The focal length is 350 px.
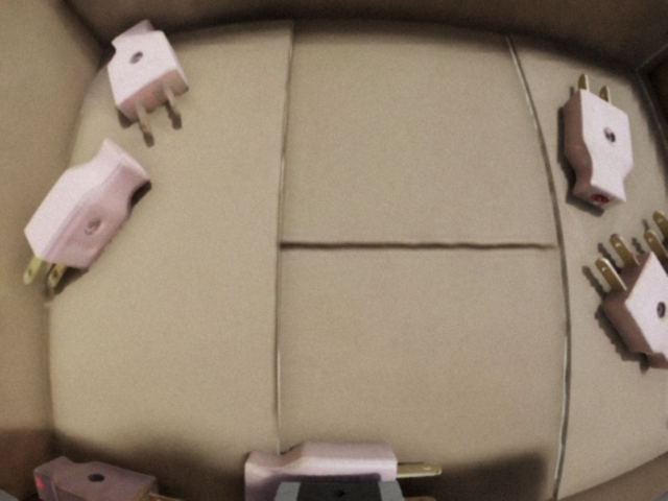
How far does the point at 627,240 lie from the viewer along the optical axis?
104 millimetres

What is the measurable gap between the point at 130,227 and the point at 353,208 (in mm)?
78

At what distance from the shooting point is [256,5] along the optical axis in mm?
115

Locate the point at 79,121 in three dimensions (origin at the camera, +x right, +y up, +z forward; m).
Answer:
(-0.113, 0.057, 0.117)

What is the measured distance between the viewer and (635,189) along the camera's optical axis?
108 mm

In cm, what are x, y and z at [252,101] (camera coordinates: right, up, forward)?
(-3.0, 5.4, 11.5)

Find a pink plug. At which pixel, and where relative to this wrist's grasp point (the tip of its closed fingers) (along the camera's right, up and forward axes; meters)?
[596, 160], offset (0.092, 0.098, 0.022)

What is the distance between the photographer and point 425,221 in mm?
109

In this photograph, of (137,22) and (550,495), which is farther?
(137,22)

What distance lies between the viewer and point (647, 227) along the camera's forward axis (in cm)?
10.5

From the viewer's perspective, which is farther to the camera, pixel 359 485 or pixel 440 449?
pixel 440 449

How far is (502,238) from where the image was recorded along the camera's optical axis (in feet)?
0.352

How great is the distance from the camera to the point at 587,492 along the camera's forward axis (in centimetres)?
8.5

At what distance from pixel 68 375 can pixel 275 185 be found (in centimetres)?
10.7

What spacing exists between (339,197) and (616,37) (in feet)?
0.525

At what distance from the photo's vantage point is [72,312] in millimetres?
102

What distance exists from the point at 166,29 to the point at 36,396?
0.540ft
